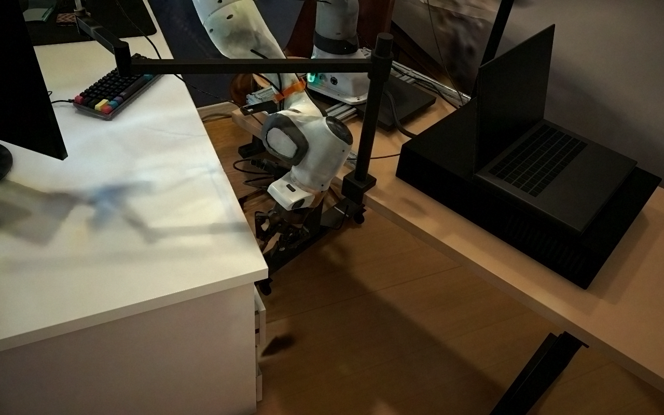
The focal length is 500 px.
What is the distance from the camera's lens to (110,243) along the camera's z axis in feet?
3.29

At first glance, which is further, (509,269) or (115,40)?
(509,269)

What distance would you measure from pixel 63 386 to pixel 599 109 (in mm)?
1722

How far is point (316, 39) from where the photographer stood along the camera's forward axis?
136.2 centimetres

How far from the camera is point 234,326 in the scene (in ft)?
3.89

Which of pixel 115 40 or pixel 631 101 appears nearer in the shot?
pixel 115 40

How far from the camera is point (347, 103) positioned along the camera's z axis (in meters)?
1.37

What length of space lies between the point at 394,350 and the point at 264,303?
0.49 metres

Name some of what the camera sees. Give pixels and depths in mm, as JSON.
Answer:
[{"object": "laptop", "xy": [535, 168], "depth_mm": 1100}, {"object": "black keyboard", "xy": [116, 96], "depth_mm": 1328}, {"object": "large black box", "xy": [431, 152], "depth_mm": 1145}]

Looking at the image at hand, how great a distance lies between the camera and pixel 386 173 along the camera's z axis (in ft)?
4.03

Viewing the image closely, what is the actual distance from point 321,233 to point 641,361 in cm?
123.5

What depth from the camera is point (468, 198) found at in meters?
1.10

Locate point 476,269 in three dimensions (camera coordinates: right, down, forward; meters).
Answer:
(0.300, 0.128, 1.043)

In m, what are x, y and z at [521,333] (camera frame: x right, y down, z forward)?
(0.692, 0.459, 1.843)

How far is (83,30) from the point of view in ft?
3.03

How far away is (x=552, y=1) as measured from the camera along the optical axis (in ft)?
6.89

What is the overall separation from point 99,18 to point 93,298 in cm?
118.1

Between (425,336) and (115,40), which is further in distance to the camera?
(425,336)
